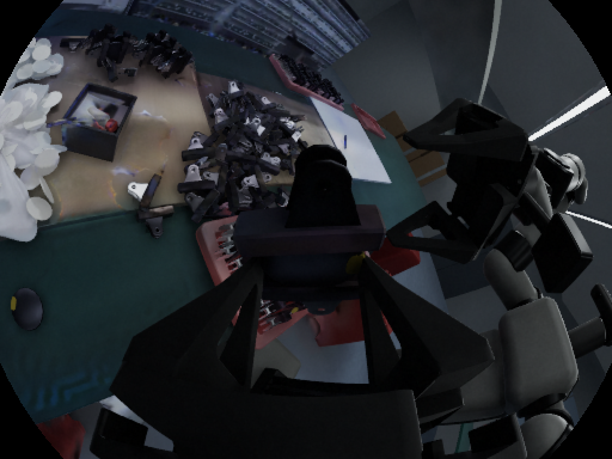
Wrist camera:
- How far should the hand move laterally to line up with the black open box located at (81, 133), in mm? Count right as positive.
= -300
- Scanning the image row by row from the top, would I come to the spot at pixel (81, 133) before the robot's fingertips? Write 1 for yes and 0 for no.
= 1
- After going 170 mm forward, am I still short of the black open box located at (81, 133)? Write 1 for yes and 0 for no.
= 0
